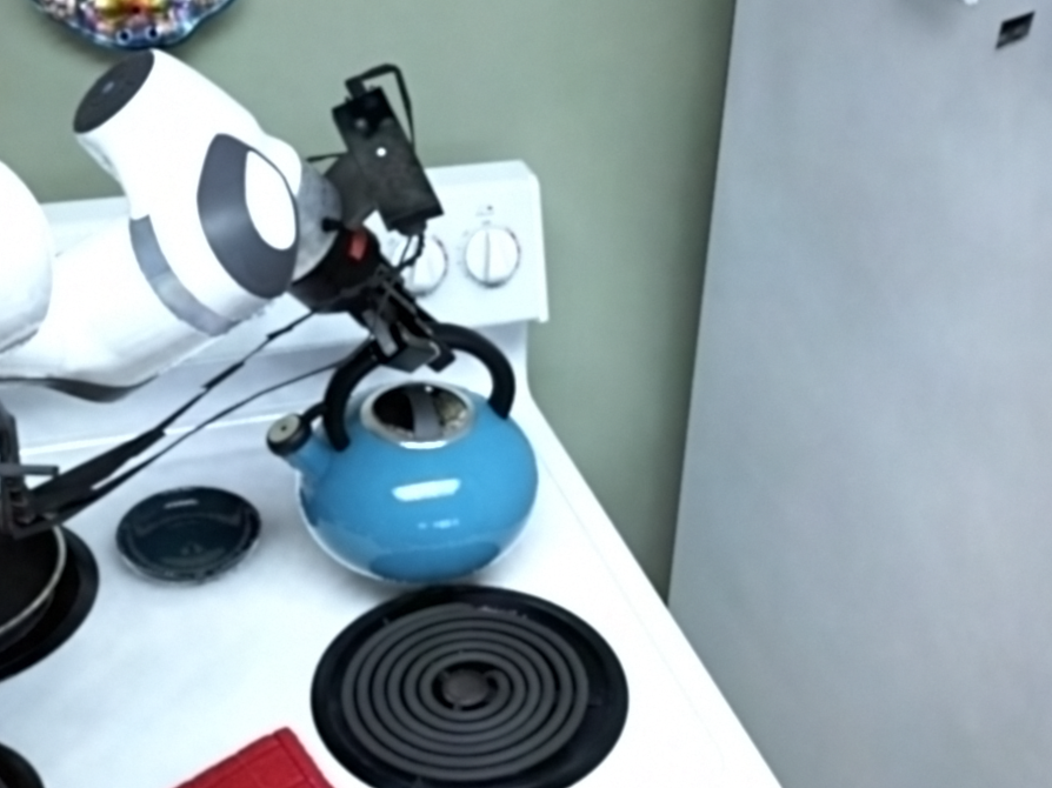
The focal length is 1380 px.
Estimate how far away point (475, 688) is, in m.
1.070
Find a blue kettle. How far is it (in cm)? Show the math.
Position in the image: (458, 532)
Opposite edges: (303, 516), (512, 410)
Size in pixels = sqrt((512 - 303)^2 + (516 - 410)^2) = 234 px
Real size ≈ 19.1 cm
Distance = focal length * real size / size in pixels = 1380 * 19.1 / 234 = 112.6 cm
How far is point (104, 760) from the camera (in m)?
1.009
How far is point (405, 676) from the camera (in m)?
1.125
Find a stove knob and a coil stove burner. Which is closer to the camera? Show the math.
Stove knob: pixel (483, 259), depth ≈ 132.8 cm
Coil stove burner: pixel (468, 693), depth ≈ 106.6 cm
Depths: 106.6 < 132.8
Closer: coil stove burner
